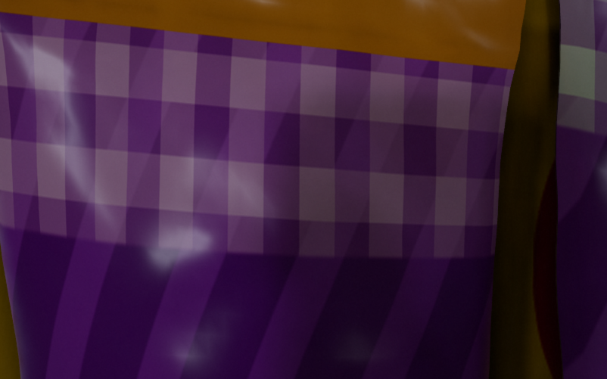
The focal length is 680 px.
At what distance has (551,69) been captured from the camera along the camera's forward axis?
0.108m

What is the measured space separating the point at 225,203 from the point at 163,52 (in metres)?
0.023

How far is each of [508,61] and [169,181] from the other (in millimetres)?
51

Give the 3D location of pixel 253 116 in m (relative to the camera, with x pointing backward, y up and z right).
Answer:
(-0.092, 0.010, -0.007)

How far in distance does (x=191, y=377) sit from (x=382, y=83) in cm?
4.8

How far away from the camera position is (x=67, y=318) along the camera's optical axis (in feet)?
0.303

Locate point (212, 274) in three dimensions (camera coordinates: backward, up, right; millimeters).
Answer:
(-90, -11, -12)

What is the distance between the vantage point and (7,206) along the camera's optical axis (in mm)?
96

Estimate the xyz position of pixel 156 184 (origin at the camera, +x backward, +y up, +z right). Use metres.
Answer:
(-0.090, 0.001, -0.020)

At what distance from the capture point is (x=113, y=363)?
9.1 cm

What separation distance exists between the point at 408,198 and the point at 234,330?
30 millimetres

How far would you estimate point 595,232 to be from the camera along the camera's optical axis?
0.098 m

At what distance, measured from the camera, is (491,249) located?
0.100 m

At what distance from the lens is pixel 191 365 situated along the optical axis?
3.53 inches

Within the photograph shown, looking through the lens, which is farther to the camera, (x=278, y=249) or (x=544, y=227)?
(x=544, y=227)

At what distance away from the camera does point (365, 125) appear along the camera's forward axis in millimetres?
93

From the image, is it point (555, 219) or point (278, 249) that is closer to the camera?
point (278, 249)

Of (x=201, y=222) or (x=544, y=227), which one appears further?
(x=544, y=227)

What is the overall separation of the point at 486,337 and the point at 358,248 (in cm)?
2.6

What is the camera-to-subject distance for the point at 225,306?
90mm

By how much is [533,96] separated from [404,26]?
0.085 ft
